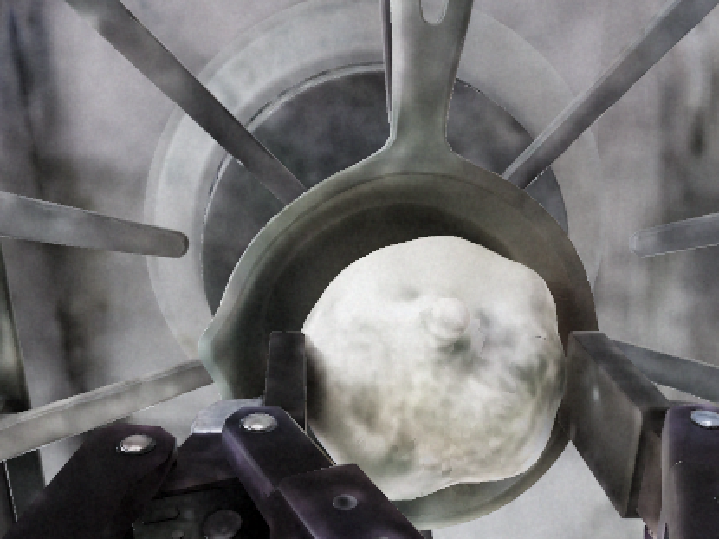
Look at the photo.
Prompt: How far back from the lens is point [468, 136] (centimetres)? Answer in a sentence.
Response: Point [468, 136] is at a depth of 24.0 centimetres.

Prompt: please estimate depth for point [101, 274]
I need it in centimetres. Answer in a sentence.
Response: The image puts point [101, 274] at a depth of 28.1 centimetres.

Prompt: Is point [28, 253] more in the foreground than point [350, 179]? (Y/N)
Response: N

Prompt: From the camera's point of view, which is nearer: point [520, 208] or point [707, 96]? Answer in a sentence.
Response: From the camera's viewpoint, the closer of point [520, 208] and point [707, 96] is point [520, 208].

Prompt: What is the direct line distance between point [520, 208] and point [707, 96] (centimetres)? Answer in a sentence.
Response: From point [520, 208] to point [707, 96] it is 12.3 centimetres.

